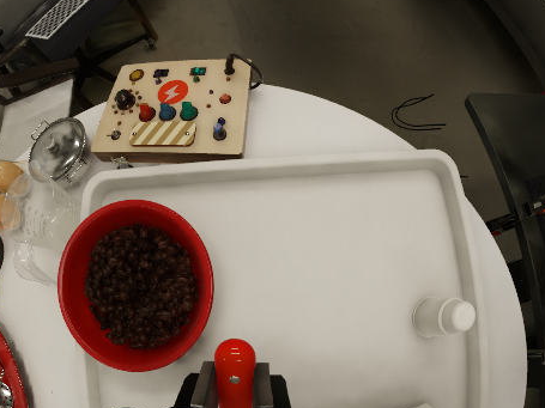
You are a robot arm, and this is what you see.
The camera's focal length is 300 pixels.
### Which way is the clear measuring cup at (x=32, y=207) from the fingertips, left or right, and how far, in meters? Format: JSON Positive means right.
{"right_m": -0.264}

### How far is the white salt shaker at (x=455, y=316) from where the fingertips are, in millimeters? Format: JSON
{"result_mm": 206}

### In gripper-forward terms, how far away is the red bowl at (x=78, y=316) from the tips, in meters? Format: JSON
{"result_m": 0.125}

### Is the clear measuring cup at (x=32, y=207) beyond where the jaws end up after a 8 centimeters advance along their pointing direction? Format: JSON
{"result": true}

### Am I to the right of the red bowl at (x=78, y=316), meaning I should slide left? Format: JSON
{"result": true}

